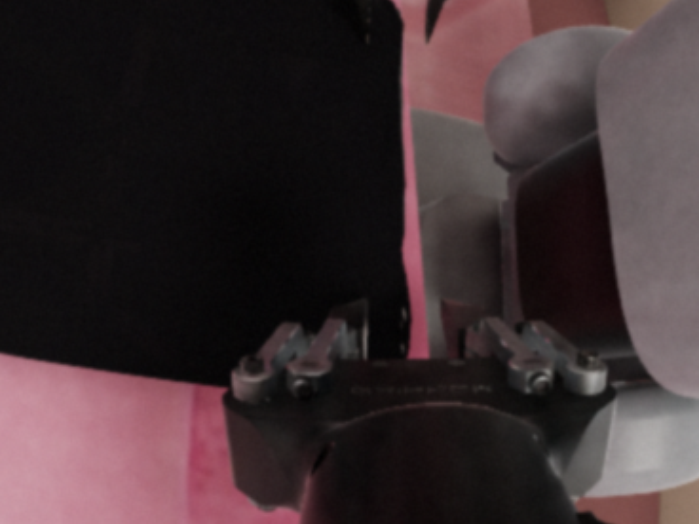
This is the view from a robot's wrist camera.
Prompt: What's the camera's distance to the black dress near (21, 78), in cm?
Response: 20.7cm.

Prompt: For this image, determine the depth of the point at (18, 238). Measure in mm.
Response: Roughly 197mm.

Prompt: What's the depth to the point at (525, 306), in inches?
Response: It's about 11.2in away.

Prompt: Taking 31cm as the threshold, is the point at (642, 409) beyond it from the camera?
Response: No

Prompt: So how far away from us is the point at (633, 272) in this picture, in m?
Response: Approximately 0.181m.

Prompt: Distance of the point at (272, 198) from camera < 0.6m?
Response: Yes

